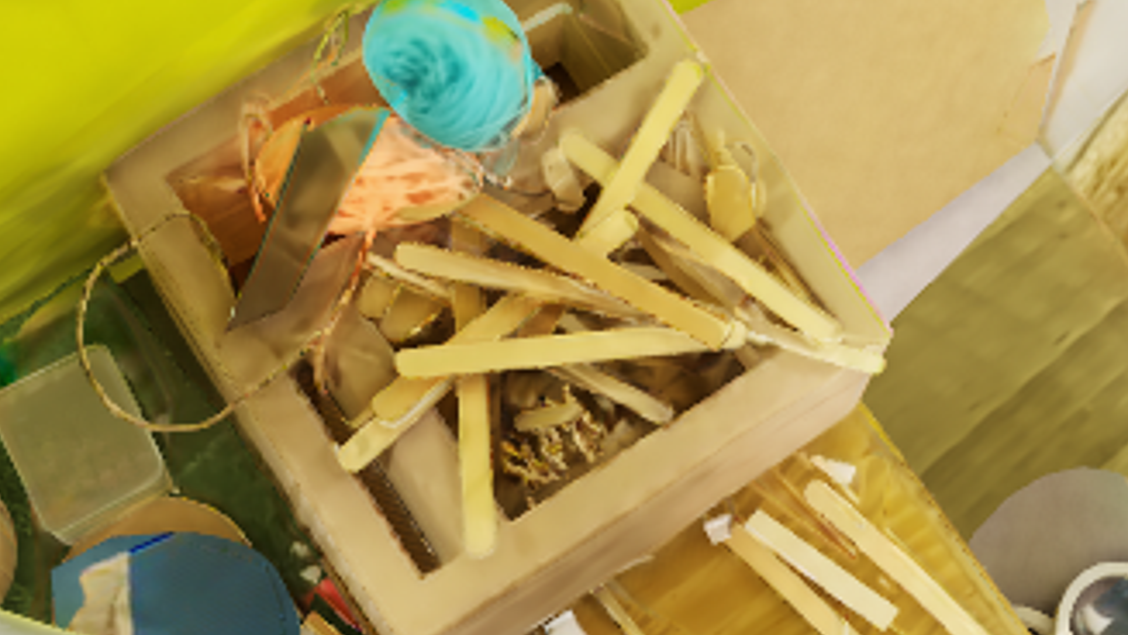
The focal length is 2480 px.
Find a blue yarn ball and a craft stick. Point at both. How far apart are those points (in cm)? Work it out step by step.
Blue yarn ball: pixel (419, 60), depth ≈ 77.8 cm
Craft stick: pixel (715, 246), depth ≈ 82.5 cm
Gap across the image ≈ 10.8 cm
Depth gap = 82.5 − 77.8 = 4.7 cm
Total distance = √(gap across the image² + depth gap²) = √(10.8² + 4.7²) = 11.8 cm
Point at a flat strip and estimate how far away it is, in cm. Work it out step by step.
Position in the image: (322, 160)
Edge pixels: (246, 324), (356, 104)
Size in pixels = √((356 − 246)² + (324 − 104)²) = 246 px
Actual size ≈ 8.0 cm
Distance from the camera = focal length × actual size ÷ size in pixels = 2480 × 8.0 ÷ 246 = 80.7 cm
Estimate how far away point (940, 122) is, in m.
1.20
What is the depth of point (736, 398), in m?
0.81
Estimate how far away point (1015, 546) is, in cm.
105.9
